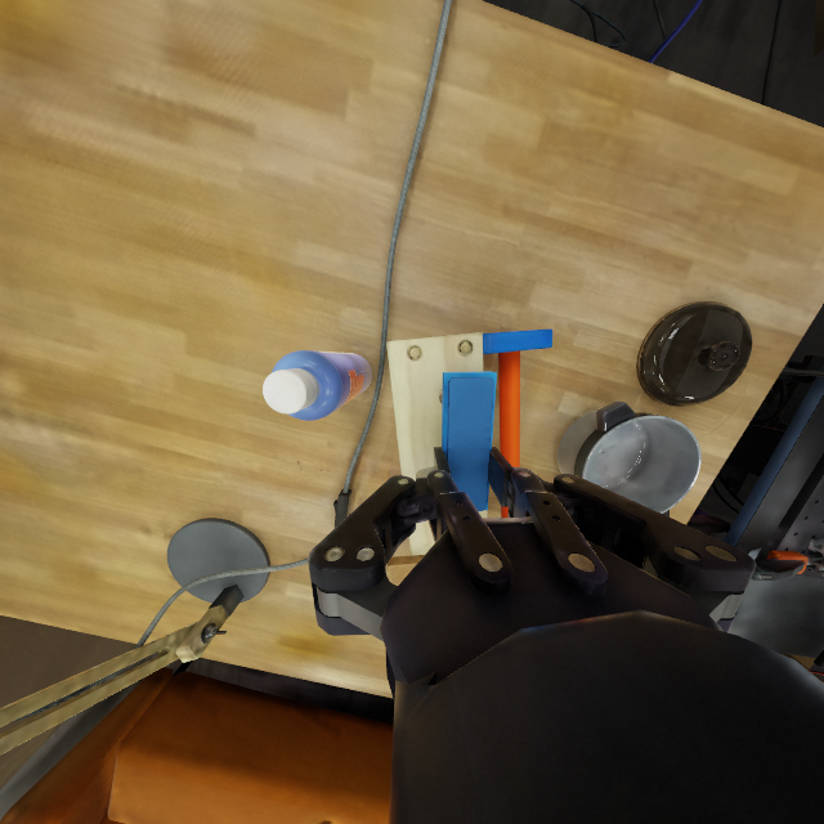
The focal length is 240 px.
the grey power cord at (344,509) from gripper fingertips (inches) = 9
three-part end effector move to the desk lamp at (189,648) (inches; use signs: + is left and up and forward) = (12, -11, 2)
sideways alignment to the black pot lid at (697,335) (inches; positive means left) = -11
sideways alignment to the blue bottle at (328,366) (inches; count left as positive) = 4
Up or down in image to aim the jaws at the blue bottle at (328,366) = up
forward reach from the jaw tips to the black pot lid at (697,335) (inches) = 5
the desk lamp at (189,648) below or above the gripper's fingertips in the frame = below
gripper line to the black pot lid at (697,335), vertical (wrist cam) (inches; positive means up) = 4
